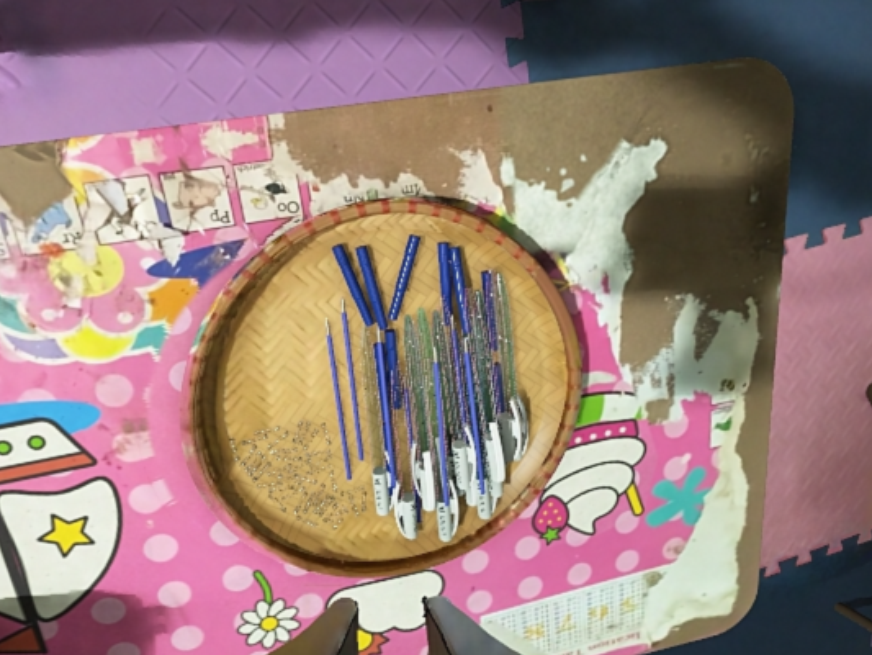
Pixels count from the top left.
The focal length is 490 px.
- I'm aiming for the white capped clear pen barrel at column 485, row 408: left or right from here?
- Right
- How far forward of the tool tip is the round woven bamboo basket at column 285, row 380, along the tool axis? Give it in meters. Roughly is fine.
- 0.21 meters
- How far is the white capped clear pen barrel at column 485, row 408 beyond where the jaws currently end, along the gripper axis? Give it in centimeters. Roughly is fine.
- 21 centimeters
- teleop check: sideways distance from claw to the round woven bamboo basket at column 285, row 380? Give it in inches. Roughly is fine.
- Left: 3 inches
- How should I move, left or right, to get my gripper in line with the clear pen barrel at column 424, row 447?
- Right
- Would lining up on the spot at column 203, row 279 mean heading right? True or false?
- False
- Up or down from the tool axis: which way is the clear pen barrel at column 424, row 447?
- Down
